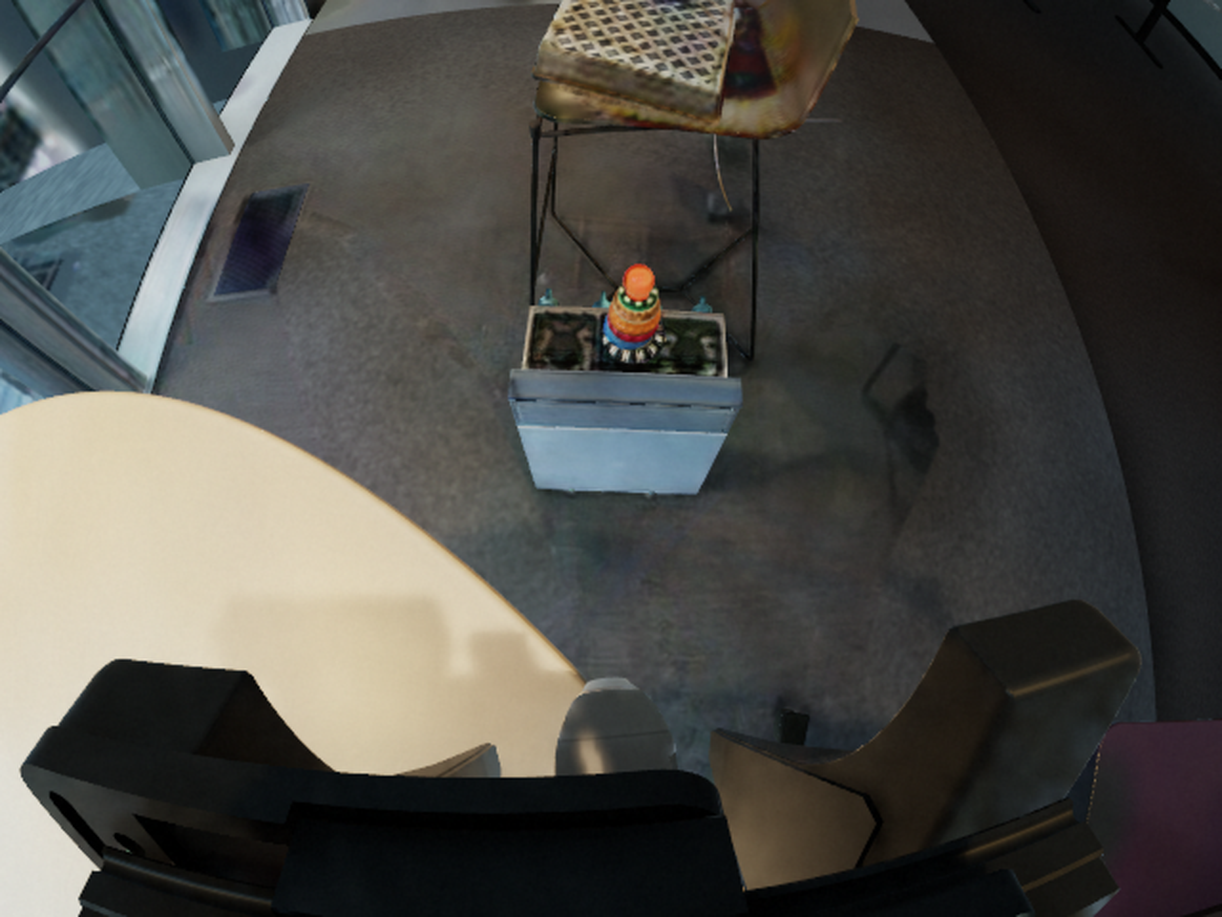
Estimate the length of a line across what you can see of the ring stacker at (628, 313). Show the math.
Actual size ≈ 8.9 cm
Edges: (607, 313), (660, 313)
Size in the image = 660 − 607 = 53 px
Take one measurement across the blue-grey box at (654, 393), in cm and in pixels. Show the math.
Actual size ≈ 36.4 cm
Edges: (509, 387), (742, 398)
Size in the image = √((742 − 509)² + (398 − 387)²) = 233 px
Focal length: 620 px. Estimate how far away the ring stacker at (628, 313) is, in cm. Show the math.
Depth = focal length × actual size ÷ size in the image = 620 × 8.9 ÷ 53 = 104.1 cm
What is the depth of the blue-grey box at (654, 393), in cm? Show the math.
Depth = focal length × actual size ÷ size in the image = 620 × 36.4 ÷ 233 = 96.9 cm
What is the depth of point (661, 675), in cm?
124.8
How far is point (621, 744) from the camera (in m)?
0.14
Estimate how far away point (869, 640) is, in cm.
127.4
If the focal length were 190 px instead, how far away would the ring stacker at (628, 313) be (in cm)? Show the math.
Depth = focal length × actual size ÷ size in the image = 190 × 8.9 ÷ 53 = 31.9 cm
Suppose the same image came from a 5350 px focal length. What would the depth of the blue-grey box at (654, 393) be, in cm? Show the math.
Depth = focal length × actual size ÷ size in the image = 5350 × 36.4 ÷ 233 = 835.8 cm
